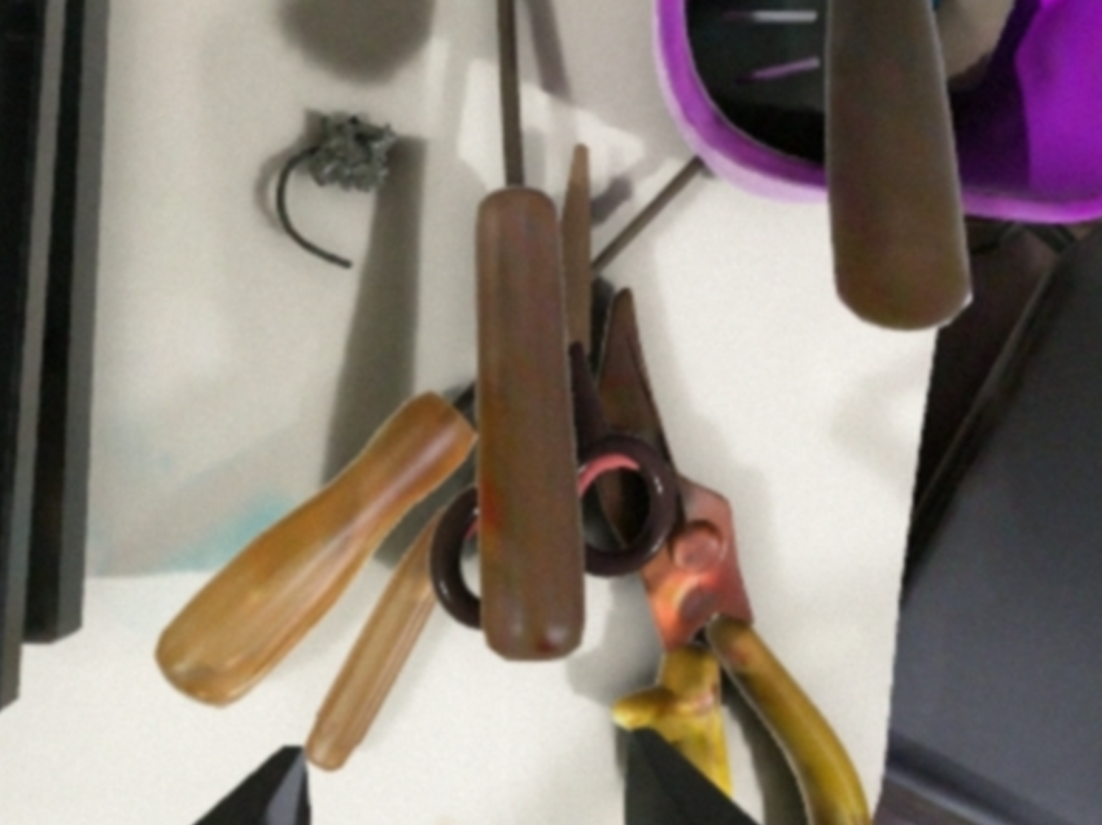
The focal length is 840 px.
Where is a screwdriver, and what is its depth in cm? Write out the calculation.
Location: (524, 278)
Edge pixels: (475, 297), (564, 296)
Size in the image = √((564 − 475)² + (297 − 296)²) = 89 px
Physical size ≈ 2.3 cm
Depth = focal length × physical size / size in the image = 840 × 2.3 / 89 = 21.7 cm
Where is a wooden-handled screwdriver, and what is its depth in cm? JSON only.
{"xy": [382, 651], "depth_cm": 22.6}
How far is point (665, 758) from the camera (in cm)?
9.4
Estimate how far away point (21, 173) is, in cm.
16.8
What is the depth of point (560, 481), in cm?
20.4
